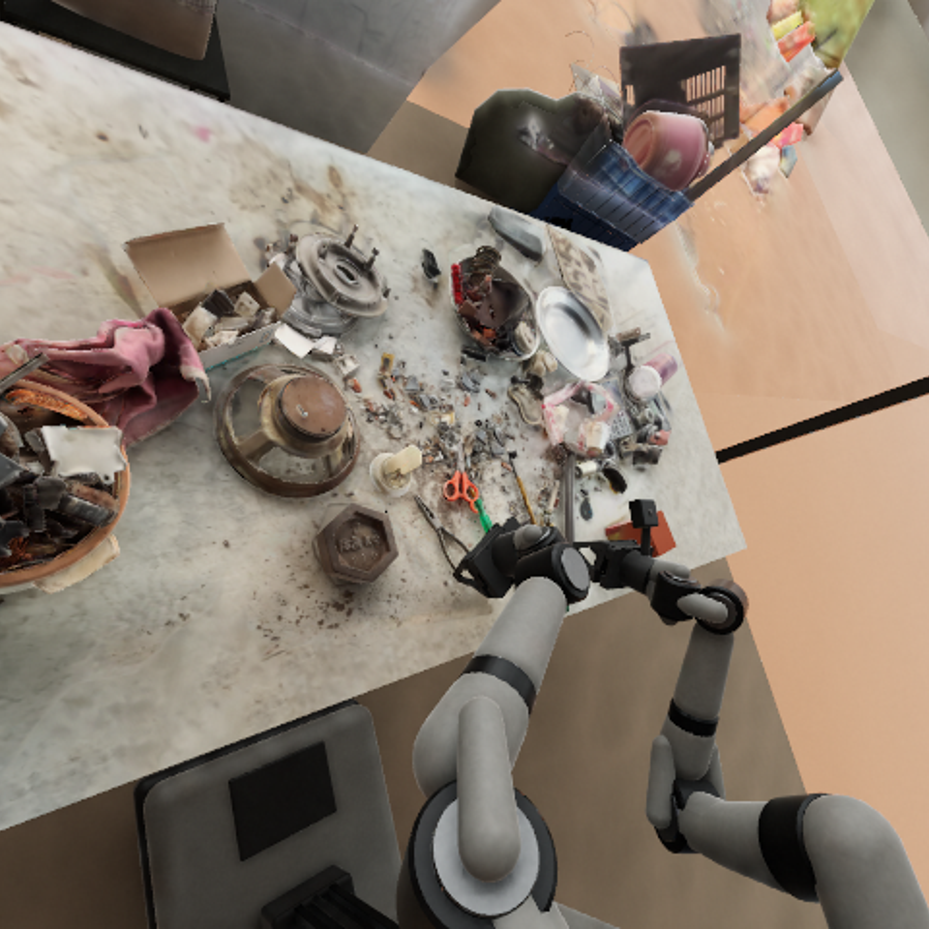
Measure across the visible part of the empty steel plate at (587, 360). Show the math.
Physical size ≈ 24.7 cm
Edge pixels: (549, 286), (597, 381)
Size in pixels = sqrt((597 - 549)^2 + (381 - 286)^2) = 106 px
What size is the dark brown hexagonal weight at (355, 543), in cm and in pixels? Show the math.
Physical size ≈ 10.6 cm
Edge pixels: (319, 553), (394, 534)
Size in pixels = sqrt((394 - 319)^2 + (553 - 534)^2) = 77 px
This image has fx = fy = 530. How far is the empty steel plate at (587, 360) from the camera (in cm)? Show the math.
Depth = focal length * physical size / size in pixels = 530 * 24.7 / 106 = 123.5 cm
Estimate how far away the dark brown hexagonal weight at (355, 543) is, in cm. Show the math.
Depth = focal length * physical size / size in pixels = 530 * 10.6 / 77 = 73.0 cm
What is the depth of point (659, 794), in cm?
69.9
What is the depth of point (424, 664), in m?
0.774
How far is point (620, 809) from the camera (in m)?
1.893
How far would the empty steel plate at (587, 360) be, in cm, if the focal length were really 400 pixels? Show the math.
Depth = focal length * physical size / size in pixels = 400 * 24.7 / 106 = 93.2 cm
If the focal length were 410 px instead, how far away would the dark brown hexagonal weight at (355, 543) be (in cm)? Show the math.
Depth = focal length * physical size / size in pixels = 410 * 10.6 / 77 = 56.4 cm
